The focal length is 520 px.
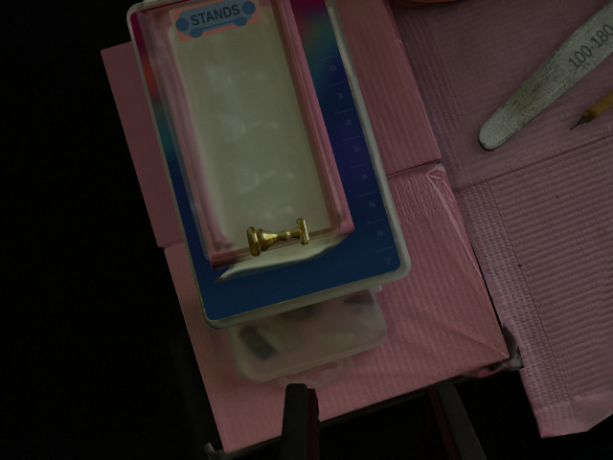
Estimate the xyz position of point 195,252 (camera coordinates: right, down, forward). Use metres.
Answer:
(-0.052, 0.011, 0.244)

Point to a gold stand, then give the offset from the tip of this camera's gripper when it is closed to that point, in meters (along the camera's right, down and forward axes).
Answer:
[256,244], offset (-0.038, -0.042, 0.079)

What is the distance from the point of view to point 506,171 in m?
0.314

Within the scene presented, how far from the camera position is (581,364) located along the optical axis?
305mm

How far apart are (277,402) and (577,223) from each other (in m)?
0.206

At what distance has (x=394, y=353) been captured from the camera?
0.286 meters

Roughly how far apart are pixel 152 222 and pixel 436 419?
0.681 feet

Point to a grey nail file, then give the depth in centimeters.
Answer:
[595,41], 31.9 centimeters

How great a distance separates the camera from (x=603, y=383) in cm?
30.5

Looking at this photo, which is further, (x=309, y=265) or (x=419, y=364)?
(x=419, y=364)

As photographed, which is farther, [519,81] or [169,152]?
[519,81]

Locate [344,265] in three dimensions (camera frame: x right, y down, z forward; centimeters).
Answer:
(1.8, 1.7, 24.5)

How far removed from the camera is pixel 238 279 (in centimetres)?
24.4

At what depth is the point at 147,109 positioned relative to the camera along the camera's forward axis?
0.294 m

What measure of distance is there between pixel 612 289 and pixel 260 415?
0.220 meters

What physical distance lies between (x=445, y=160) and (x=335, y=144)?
95 millimetres

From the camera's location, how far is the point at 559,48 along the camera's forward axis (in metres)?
0.318

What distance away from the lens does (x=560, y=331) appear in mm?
307

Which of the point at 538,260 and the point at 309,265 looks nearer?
the point at 309,265
